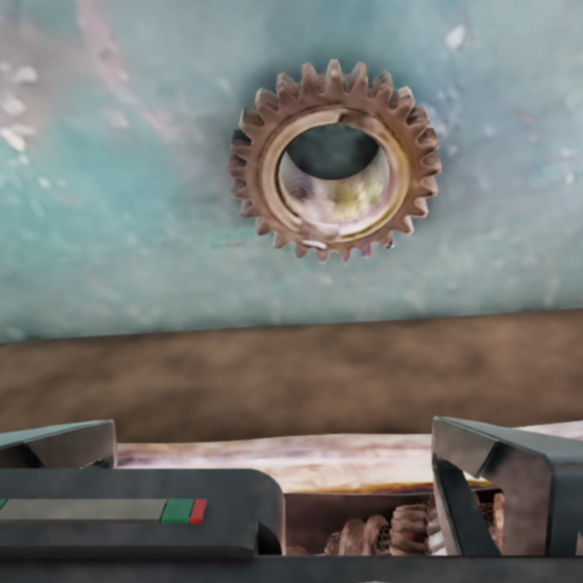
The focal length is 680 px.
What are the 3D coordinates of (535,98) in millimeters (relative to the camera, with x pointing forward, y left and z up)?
(260, -95, 75)

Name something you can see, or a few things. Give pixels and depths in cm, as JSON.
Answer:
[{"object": "steel gear", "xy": [316, 99], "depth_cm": 22.5}]

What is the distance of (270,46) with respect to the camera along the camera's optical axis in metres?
0.25

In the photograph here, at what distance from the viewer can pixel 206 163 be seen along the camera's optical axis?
0.923 feet

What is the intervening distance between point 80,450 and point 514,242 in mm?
214

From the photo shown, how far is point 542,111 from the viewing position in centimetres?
26.3

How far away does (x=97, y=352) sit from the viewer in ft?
1.05

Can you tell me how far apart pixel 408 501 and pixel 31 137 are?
0.28 meters

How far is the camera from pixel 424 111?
0.766ft

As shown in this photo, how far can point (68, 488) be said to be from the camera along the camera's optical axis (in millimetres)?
100

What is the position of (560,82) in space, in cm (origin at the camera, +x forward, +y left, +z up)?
(25.6, -10.3, 8.0)

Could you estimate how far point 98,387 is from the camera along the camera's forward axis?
0.30 m

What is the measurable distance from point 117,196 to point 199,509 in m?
0.22

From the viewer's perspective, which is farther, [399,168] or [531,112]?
[531,112]

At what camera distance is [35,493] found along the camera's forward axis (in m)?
0.10

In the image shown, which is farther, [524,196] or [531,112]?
[524,196]

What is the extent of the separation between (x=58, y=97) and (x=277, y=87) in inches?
3.81

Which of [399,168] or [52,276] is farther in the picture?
[52,276]
